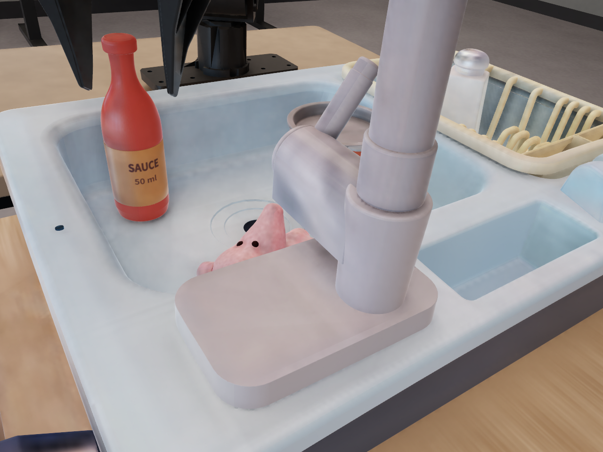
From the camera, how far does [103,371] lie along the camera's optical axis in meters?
0.158

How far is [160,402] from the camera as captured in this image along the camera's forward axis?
0.492 ft

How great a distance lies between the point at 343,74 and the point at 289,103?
4.8 cm

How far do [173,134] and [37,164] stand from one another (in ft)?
0.346

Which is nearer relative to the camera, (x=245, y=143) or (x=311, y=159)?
(x=311, y=159)

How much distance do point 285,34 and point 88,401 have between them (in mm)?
849

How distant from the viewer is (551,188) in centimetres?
27.6

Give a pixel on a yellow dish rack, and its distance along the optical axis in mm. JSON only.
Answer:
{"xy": [543, 158], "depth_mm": 285}

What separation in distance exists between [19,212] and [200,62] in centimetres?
47.2

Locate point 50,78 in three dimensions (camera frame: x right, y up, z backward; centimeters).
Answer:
(-32.1, 18.9, -65.2)

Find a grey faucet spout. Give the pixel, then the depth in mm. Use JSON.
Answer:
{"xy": [400, 104], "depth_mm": 134}

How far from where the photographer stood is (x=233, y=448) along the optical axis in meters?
0.140

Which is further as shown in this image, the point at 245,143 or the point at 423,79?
the point at 245,143

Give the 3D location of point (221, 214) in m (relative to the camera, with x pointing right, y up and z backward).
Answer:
(-0.052, 0.007, -0.332)

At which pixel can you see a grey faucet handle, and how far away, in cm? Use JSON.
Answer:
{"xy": [364, 71], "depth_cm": 18.4}

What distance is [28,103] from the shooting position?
1.918 ft

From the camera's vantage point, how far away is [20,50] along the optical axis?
73.2cm

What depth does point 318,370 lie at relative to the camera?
157 mm

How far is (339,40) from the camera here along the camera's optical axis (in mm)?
899

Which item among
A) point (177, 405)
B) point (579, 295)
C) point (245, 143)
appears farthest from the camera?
point (245, 143)
